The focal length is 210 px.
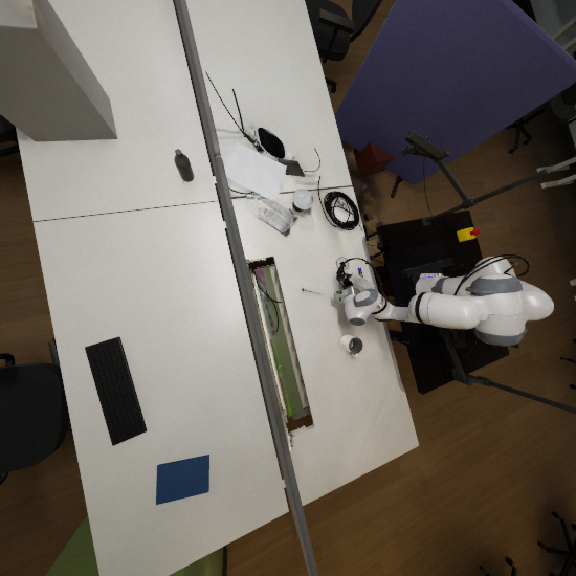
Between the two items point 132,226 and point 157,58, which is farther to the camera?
point 157,58

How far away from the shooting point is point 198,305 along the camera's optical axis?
1000 millimetres

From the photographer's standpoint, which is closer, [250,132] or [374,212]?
[250,132]

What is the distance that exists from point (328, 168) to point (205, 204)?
2.483ft

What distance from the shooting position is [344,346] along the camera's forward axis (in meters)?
1.131

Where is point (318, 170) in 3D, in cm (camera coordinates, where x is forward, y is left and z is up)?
(120.2, -18.6, 71.6)

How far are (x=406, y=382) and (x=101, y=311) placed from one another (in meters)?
2.499

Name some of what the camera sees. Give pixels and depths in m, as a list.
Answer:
- white paper sheet [255, 165]: 1.088 m
- translucent plastic bag [255, 201]: 1.083 m

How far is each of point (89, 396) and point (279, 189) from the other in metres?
1.292

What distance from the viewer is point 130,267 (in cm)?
93.5

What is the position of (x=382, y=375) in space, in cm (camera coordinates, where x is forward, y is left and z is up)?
(123.1, -55.3, -50.1)

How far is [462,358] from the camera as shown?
1.293 m

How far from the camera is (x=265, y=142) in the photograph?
1.103m

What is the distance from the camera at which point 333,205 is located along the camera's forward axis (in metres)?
1.213

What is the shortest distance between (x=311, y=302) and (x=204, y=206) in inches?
29.64

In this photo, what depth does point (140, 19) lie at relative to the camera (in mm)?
995

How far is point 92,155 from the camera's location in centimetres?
91.6

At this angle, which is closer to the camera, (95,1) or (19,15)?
(19,15)
